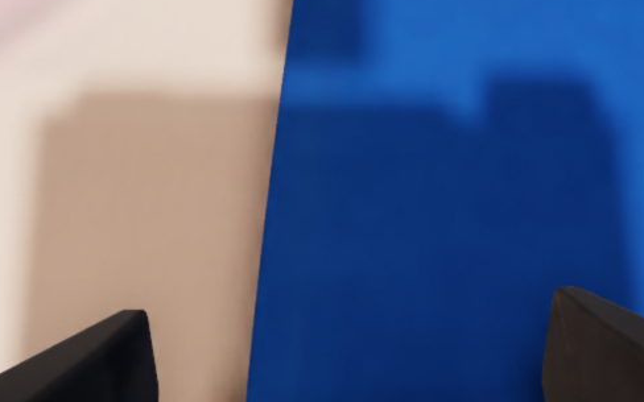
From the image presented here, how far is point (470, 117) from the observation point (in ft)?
0.453

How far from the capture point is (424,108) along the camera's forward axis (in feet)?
0.456

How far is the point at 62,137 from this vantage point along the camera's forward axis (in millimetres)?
149

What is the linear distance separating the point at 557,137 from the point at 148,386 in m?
0.084

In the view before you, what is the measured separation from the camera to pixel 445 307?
128 millimetres

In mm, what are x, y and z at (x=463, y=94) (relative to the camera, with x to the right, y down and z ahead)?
(26, -20, 139)

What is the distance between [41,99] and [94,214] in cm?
2.7

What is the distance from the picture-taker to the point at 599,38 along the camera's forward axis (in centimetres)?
14.2

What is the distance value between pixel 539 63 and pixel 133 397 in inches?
3.73

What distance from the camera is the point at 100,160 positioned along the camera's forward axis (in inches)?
5.79

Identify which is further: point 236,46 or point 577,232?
point 236,46

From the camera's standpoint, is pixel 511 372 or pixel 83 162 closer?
pixel 511 372

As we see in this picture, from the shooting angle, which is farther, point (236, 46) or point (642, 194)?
point (236, 46)

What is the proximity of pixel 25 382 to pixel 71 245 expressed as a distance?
0.263 ft

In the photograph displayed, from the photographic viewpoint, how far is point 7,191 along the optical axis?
14.6 centimetres

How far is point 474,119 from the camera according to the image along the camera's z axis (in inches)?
5.43

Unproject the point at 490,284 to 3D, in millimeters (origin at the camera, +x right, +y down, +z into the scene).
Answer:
(29, 14, 129)

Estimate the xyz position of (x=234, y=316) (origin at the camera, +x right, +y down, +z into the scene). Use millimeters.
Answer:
(-16, 21, 136)

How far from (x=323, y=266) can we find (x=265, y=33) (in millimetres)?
52

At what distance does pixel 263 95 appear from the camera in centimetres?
15.0

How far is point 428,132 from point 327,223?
0.025 m
